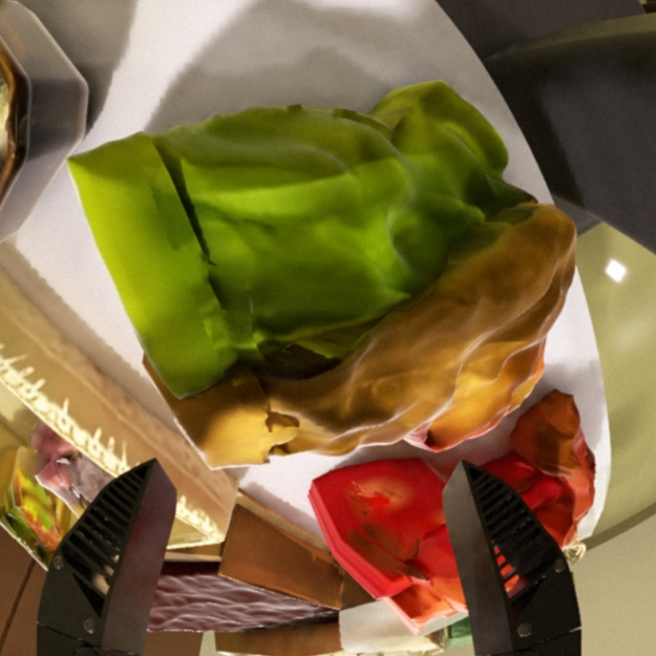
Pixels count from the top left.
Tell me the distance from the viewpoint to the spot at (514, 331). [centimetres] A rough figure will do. 14
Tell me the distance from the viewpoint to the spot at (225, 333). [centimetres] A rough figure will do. 9
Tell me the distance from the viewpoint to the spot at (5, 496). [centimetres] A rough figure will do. 22
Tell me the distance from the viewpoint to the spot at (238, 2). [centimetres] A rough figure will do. 11
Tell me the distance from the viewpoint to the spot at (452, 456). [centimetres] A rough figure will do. 27
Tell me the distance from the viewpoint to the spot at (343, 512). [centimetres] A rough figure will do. 24
